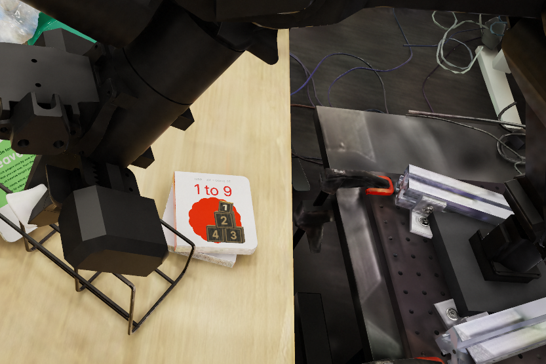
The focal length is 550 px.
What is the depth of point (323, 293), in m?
1.473
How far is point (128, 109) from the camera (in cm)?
31.6
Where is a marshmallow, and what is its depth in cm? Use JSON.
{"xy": [33, 196], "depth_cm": 38.4}
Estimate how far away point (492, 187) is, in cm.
81.5
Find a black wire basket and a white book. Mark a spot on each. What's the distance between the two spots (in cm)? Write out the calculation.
Black wire basket: at (133, 289), depth ~ 43.9 cm
White book: at (199, 210), depth ~ 60.2 cm
Difference in the image plane ~ 6.7 cm
Depth difference = 60.2 - 43.9 = 16.3 cm
Total distance = sqrt(difference in the image plane**2 + depth difference**2) = sqrt(6.7**2 + 16.3**2) = 17.6 cm
